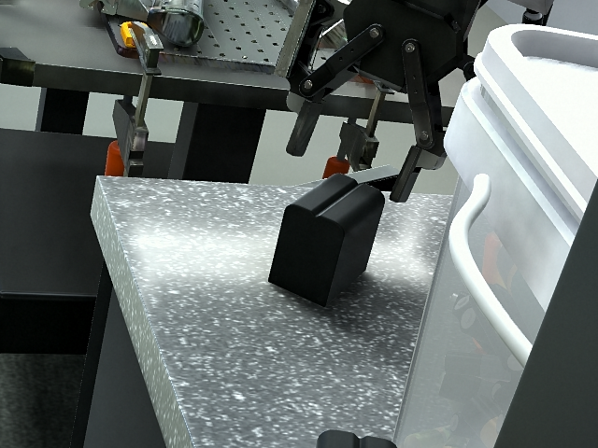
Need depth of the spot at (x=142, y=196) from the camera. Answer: Depth: 0.84 meters.
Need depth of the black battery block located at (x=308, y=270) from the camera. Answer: Depth: 0.76 meters.
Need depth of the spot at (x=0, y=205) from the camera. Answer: Depth: 1.93 meters.
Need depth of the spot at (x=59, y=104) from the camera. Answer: Depth: 2.29 meters.
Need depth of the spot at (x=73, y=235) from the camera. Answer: Depth: 1.90 meters.
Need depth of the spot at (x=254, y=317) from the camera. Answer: Depth: 0.74 meters.
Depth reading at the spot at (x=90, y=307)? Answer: Depth: 1.77 meters.
